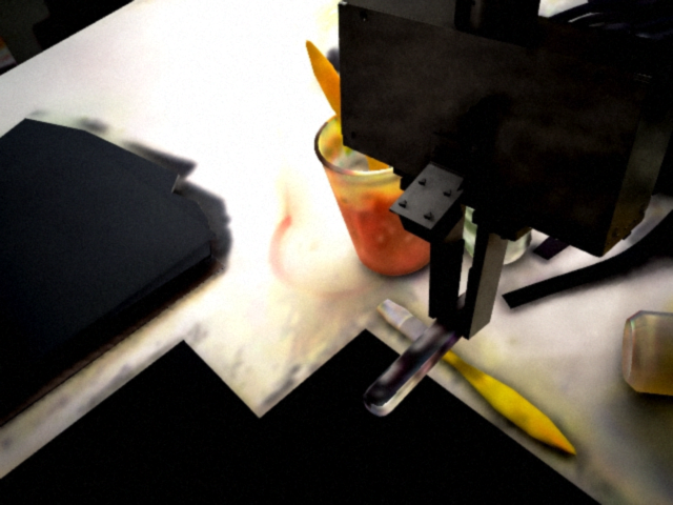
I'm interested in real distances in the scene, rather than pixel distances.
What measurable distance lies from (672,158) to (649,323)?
0.236 m

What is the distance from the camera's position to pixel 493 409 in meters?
0.495

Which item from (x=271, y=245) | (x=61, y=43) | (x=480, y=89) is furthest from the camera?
(x=61, y=43)

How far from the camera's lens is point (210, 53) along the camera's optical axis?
41.27 inches

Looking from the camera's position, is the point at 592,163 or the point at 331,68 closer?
the point at 592,163

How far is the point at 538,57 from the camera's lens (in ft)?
0.830

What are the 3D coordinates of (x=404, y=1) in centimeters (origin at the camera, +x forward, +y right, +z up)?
(31.7, 3.5, 12.9)

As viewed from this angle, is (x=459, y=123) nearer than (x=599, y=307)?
Yes

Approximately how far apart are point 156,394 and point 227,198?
0.276 m

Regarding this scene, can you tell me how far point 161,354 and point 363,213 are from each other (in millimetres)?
239

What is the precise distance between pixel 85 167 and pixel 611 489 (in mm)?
707

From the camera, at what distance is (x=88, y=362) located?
1.977 feet

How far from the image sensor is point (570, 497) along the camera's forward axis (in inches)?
17.13

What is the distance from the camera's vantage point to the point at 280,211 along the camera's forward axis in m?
0.718

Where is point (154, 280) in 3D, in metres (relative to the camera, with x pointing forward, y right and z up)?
(0.640, -0.189, -0.029)

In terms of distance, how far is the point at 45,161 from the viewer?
845mm

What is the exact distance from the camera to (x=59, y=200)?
77.2cm
